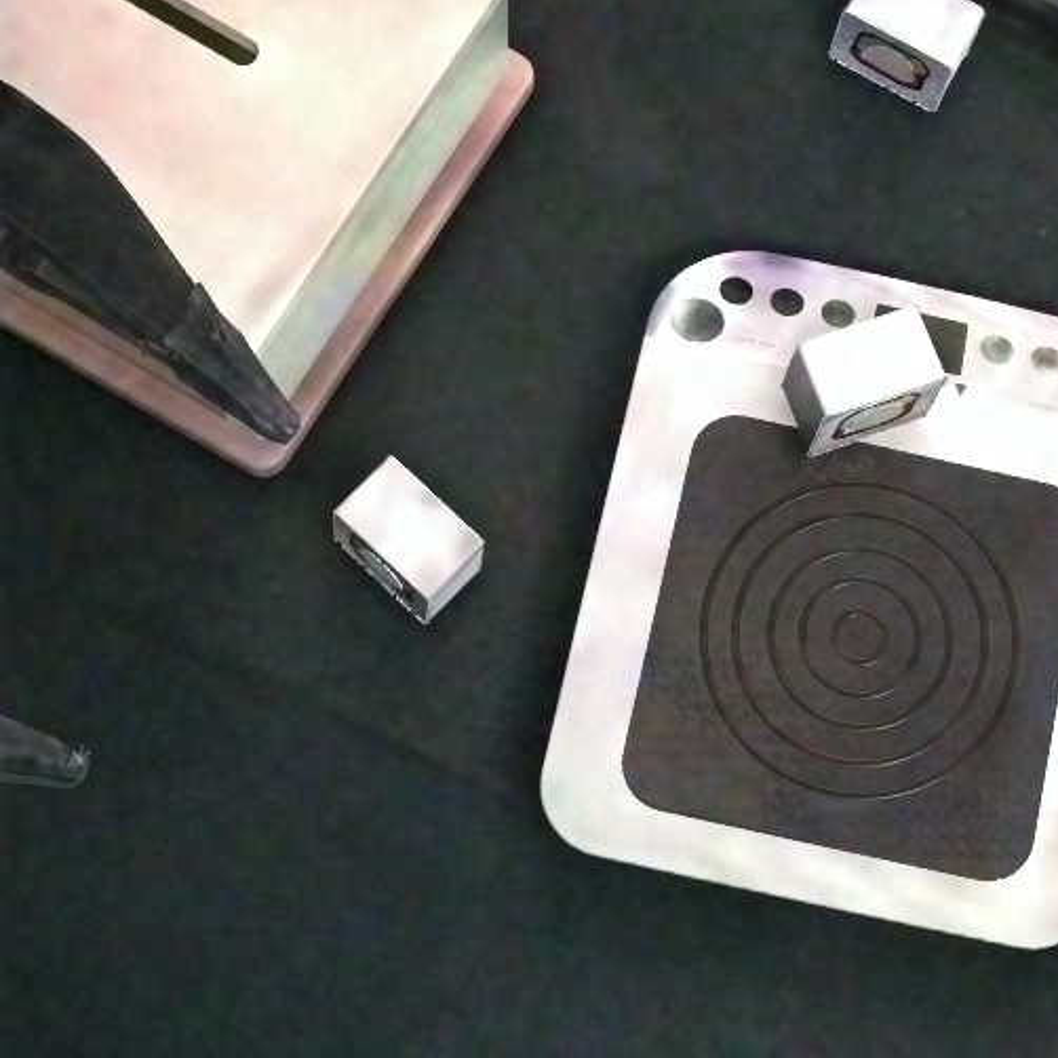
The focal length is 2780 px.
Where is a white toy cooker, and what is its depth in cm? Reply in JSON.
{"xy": [789, 694], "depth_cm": 76.0}
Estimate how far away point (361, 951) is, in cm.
75.6
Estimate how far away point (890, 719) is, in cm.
76.1
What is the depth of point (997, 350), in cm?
80.7
